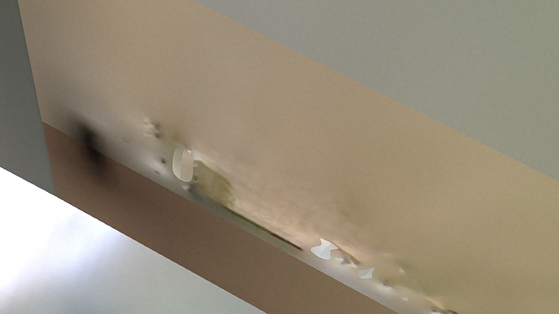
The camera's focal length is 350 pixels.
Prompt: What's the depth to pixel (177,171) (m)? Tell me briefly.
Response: Pixel (177,171) has a depth from the camera of 1.26 meters.

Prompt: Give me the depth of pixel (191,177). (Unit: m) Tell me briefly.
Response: The camera depth at pixel (191,177) is 1.27 meters.

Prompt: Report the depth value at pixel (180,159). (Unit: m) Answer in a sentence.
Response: Relative to the camera, pixel (180,159) sits at a depth of 1.21 meters.

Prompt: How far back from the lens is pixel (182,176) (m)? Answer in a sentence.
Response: Relative to the camera, pixel (182,176) sits at a depth of 1.27 meters.

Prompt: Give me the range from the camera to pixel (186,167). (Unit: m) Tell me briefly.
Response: Pixel (186,167) appears at a camera distance of 1.22 meters.

